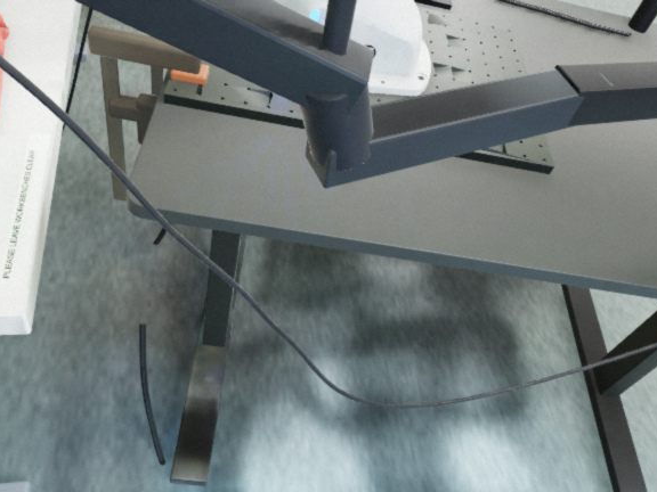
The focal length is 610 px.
Q1. how far between pixel (500,75) and pixel (392,57)
1) 18 centimetres 2) 13 centimetres
A1. 1)

Q2. Which of the two, pixel (246,92) or pixel (500,75), is further from the camera?
1) pixel (500,75) 2) pixel (246,92)
A2. 1)

Q3. Which is farther out, pixel (216,232) or pixel (259,178)?
1) pixel (216,232) 2) pixel (259,178)
A3. 1)

Q4. in the picture how much farther away pixel (392,57) is than pixel (564,70)
1) 45 centimetres 2) 19 centimetres 3) 29 centimetres
A4. 1)

Q5. How far is pixel (564,70) located from pixel (259,178)?
1) 40 centimetres 2) 80 centimetres
A5. 1)

